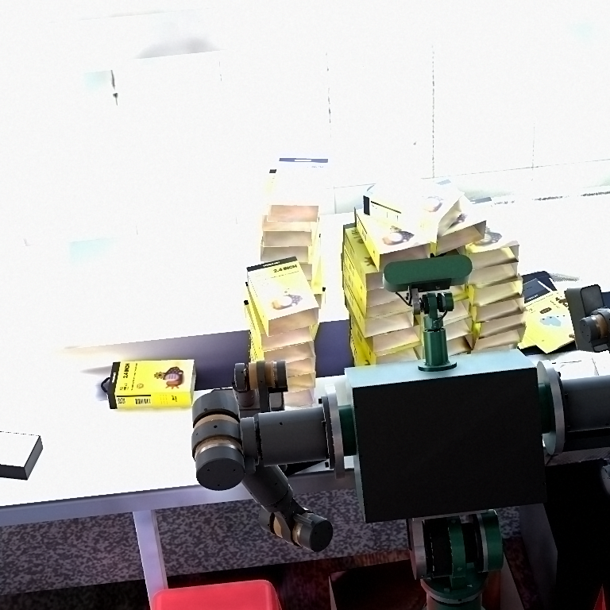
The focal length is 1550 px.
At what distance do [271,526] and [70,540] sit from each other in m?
1.247

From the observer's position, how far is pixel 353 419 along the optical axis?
8.791ft

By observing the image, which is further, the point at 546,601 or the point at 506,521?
the point at 506,521

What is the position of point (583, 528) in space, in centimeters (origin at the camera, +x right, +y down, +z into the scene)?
(72.0, 57.8, 400.2)

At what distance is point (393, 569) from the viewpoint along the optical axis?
11.664 ft

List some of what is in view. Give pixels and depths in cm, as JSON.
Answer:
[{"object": "open yellow box", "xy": [164, 385], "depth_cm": 338.5}]

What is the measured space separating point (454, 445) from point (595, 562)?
1060mm

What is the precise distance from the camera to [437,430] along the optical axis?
2.638 meters

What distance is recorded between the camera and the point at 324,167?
337.8cm

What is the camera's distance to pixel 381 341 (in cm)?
331.5

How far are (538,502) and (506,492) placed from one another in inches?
2.37

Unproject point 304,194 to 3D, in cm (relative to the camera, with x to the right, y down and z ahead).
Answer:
(-0.1, -23.4, 329.6)

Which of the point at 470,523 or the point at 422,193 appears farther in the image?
the point at 422,193

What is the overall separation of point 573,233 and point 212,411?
4.575 feet

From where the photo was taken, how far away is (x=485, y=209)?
3.293 m

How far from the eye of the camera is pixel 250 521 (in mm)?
4115

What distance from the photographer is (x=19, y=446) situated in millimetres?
3268

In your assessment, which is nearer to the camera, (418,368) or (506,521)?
(418,368)
